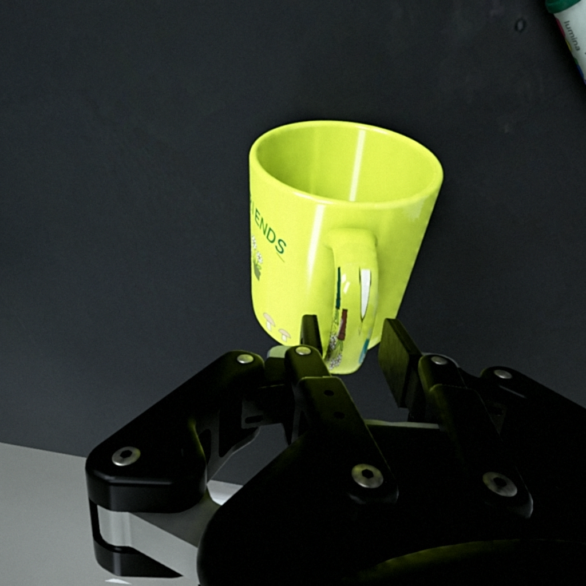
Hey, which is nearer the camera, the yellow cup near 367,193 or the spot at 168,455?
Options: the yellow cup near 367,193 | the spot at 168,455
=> the spot at 168,455
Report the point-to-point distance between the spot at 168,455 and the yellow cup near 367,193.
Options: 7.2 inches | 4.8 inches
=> 7.2 inches
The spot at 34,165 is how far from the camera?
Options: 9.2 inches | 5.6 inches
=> 9.2 inches
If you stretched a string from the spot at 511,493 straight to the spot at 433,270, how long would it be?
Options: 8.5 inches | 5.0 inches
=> 8.5 inches
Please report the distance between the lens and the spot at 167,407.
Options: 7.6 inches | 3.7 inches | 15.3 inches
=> 3.7 inches
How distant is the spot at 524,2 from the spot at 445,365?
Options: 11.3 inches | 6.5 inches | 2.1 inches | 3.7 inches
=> 6.5 inches
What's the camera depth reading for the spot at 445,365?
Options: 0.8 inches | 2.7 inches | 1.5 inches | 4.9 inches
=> 4.9 inches
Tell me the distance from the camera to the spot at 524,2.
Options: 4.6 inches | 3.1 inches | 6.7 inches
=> 6.7 inches
